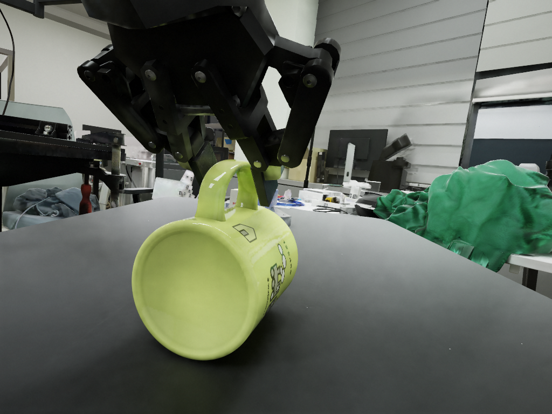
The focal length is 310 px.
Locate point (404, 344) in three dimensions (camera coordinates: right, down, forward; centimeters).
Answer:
(9.5, 10.2, 22.9)

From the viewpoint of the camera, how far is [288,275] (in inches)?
9.06

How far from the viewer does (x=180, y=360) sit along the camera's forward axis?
18.4cm

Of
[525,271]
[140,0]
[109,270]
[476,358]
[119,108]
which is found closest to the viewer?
[140,0]

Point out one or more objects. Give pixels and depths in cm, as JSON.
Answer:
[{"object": "yellow green mug", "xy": [185, 267], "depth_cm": 18.1}, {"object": "crumpled clothing", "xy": [60, 200], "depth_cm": 165.8}]

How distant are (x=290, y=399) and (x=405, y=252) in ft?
1.437

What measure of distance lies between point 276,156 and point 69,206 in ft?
6.104

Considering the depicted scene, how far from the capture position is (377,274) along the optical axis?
39.5cm

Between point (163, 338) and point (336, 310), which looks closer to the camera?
point (163, 338)

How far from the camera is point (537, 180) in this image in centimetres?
87.1

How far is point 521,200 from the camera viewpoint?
802 millimetres

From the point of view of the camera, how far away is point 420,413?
16.2 cm

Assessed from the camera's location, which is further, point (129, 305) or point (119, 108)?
point (129, 305)

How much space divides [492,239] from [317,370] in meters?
0.781

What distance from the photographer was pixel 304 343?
216 millimetres

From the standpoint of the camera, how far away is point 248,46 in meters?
0.131

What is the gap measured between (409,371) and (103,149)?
2.393 ft

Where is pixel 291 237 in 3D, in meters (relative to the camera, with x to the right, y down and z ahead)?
(0.012, 0.025, 0.249)
